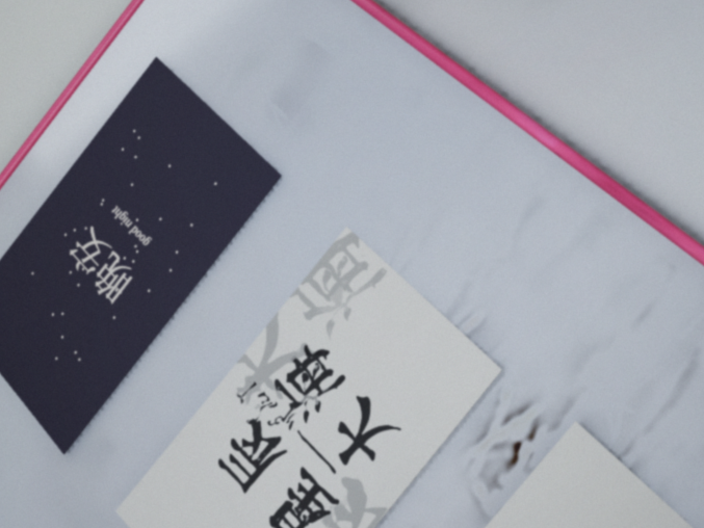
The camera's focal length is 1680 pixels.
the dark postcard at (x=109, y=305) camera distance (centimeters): 69
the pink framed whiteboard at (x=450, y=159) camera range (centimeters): 63
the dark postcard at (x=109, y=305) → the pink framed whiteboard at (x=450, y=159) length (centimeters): 16
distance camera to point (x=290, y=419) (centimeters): 63
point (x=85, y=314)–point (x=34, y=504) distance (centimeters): 8
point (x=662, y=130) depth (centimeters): 60
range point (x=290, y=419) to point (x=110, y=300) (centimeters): 11
